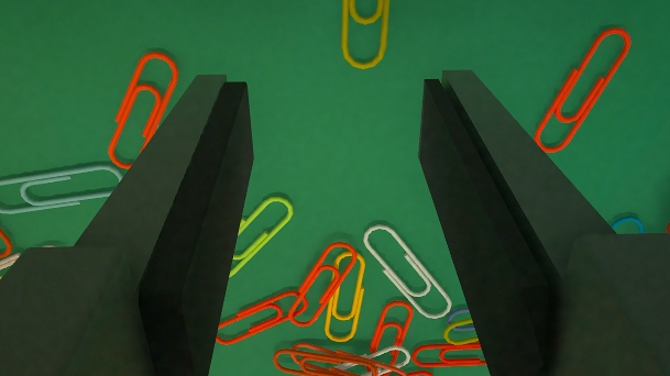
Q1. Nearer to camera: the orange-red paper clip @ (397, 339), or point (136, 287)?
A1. Point (136, 287).

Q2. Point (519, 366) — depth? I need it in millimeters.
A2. 44 millimeters.

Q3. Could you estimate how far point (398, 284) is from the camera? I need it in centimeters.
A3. 13.7 centimeters.

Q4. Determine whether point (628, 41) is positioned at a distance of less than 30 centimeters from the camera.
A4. Yes.

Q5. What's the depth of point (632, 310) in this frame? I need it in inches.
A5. 1.3 inches.

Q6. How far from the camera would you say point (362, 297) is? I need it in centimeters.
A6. 14.0 centimeters.

